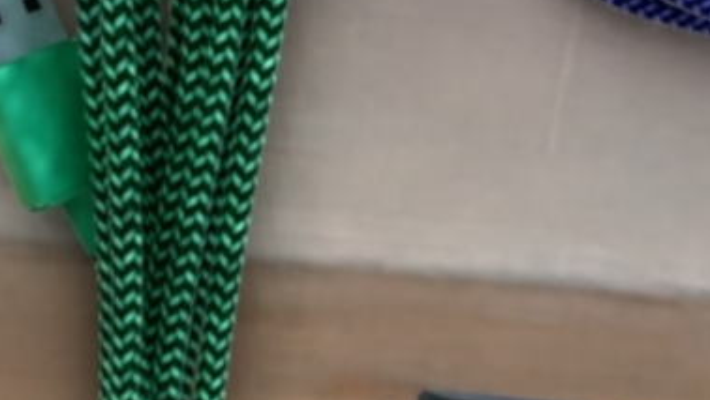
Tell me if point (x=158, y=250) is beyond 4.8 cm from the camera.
yes
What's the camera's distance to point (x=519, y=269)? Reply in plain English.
It's about 13.8 cm away.
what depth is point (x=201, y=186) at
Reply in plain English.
Roughly 11.3 cm from the viewpoint.
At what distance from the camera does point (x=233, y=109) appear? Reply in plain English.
12.0 cm.
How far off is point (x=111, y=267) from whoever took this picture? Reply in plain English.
About 11.1 cm from the camera.
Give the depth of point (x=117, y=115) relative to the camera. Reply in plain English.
Estimated at 10.4 cm.
